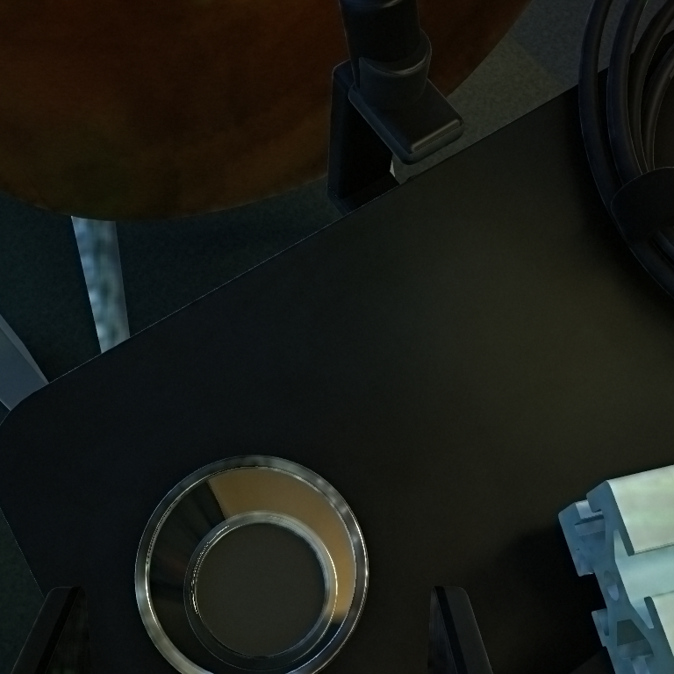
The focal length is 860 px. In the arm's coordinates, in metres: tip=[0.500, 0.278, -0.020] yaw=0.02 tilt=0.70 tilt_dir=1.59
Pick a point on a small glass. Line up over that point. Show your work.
Small glass: at (231, 547)
Going straight down, the gripper lands at: (268, 622)
Offset right in the image: about -0.010 m
Offset up in the image: about 0.017 m
Image right, in the arm's axes = (cos(yaw), sin(yaw)) = (cos(0.02), sin(0.02)) = (1.000, 0.020)
Image up, in the arm's axes = (-sin(yaw), cos(yaw)) = (-0.020, 1.000)
Move = offset right * image right + offset up * image up = -0.010 * (1.000, 0.020) + 0.017 * (-0.020, 1.000) = (-0.010, 0.017) m
New position = tip + move = (0.500, 0.278) + (-0.010, 0.017) = (0.490, 0.295) m
Distance to move = sqrt((-0.010)^2 + 0.017^2) = 0.01972 m
Lined up already (within 0.02 m)? 0.01972 < 0.02, so yes
